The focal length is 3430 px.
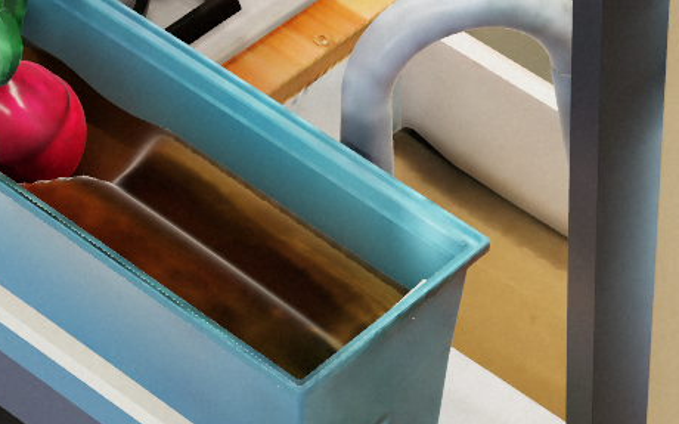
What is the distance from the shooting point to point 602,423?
1138mm

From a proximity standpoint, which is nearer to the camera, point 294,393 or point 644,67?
point 644,67

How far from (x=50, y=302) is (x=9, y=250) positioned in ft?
0.08

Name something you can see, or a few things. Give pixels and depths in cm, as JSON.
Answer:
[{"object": "toy radish", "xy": [14, 95], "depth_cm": 127.5}, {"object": "blue planter", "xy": [176, 278], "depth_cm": 123.1}]

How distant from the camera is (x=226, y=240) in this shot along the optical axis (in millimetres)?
1259

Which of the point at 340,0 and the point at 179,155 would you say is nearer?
the point at 179,155

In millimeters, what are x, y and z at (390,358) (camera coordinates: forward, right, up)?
(1217, 18, -52)

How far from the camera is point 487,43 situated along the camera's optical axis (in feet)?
7.82

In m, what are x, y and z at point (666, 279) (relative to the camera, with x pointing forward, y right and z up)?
(1.105, 0.105, -0.022)

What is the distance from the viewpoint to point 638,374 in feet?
3.74

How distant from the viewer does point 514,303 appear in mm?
1548

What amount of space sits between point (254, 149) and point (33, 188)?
84mm

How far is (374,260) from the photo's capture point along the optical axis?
1.26 metres

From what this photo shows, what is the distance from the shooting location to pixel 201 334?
3.947 ft

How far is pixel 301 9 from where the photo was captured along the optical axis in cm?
155.7

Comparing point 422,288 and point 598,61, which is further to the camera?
point 422,288

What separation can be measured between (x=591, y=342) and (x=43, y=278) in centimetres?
25.4

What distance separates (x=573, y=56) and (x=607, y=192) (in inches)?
2.15
